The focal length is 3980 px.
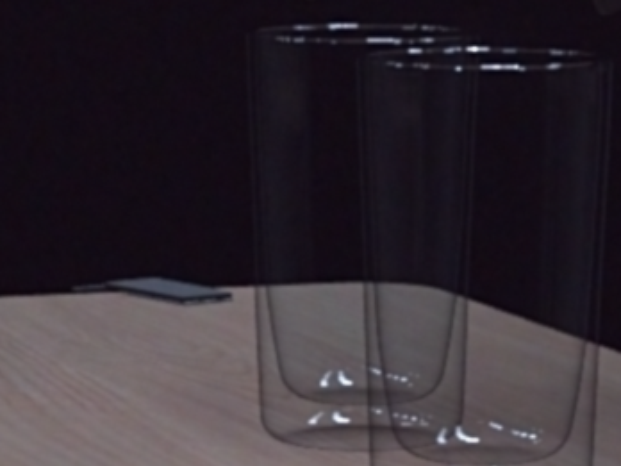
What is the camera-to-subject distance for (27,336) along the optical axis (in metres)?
1.28

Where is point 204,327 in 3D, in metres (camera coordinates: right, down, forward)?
(-0.035, 0.031, 1.297)

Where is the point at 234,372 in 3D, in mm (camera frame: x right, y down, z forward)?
(-23, 42, 1201)

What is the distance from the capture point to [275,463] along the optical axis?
41.05 inches

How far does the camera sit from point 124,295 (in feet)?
4.52

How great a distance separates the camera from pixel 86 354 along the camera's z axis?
123.8 centimetres

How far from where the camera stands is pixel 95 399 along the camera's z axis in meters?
1.15

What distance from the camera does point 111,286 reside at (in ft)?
4.54

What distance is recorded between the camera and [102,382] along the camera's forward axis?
3.871 ft

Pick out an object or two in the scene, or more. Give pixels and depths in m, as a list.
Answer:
- clear drinking glass [486,350]: 0.952 m

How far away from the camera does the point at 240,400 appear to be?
1146mm
